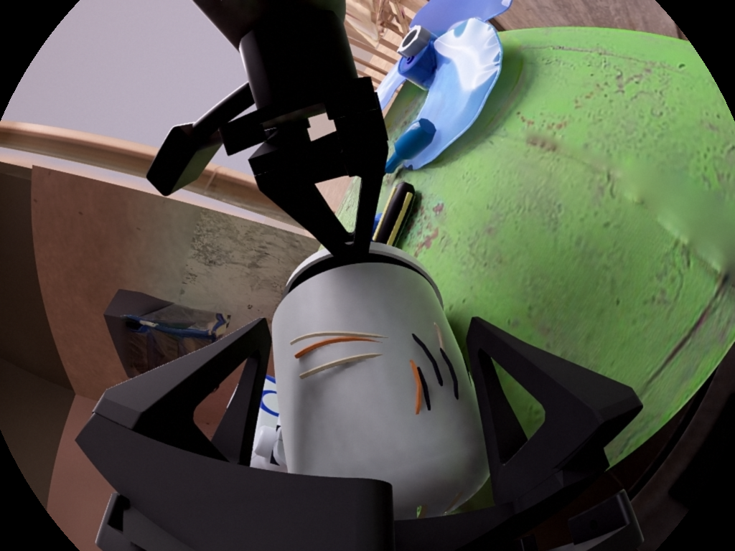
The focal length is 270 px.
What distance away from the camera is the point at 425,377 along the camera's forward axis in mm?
105

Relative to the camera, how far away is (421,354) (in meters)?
0.113

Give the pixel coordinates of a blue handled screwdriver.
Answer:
(420,129)

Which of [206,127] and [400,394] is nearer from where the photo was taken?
[400,394]

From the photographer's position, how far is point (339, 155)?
11.6cm

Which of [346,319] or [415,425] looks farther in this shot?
[346,319]

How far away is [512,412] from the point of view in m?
0.087

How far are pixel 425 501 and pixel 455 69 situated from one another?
339 millimetres

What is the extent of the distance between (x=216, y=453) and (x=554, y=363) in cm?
10.4

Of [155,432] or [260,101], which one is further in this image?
[260,101]

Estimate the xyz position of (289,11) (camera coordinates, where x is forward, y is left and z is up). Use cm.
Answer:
(8.3, 3.7, 12.4)

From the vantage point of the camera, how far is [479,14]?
20.5 cm

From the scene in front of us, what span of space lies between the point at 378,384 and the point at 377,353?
0.014m

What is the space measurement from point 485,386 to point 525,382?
0.098ft

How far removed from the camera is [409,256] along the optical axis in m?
0.179

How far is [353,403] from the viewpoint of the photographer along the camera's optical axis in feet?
0.317

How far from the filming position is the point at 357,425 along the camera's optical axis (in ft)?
0.298

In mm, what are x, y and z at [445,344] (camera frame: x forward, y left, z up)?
(126, -38, -33)
